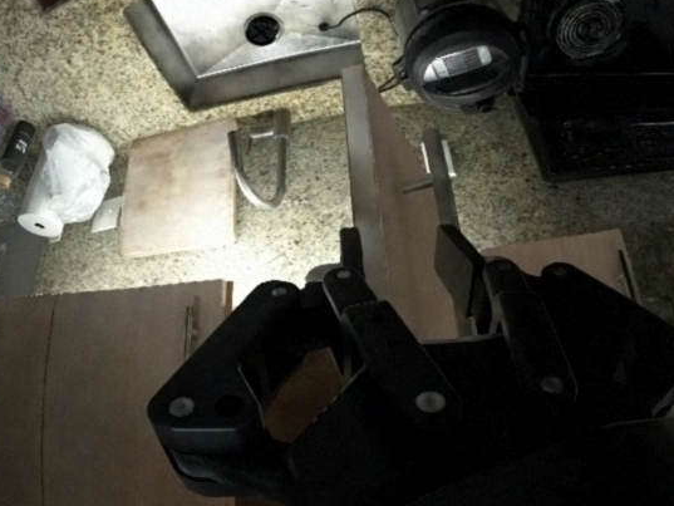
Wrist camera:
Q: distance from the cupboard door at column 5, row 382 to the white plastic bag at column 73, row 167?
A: 63.1 centimeters.
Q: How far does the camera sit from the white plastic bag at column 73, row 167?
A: 99.0 centimeters.
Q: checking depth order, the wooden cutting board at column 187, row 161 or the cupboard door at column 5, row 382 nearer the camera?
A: The cupboard door.
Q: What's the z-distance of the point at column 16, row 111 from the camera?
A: 93.3 centimeters.
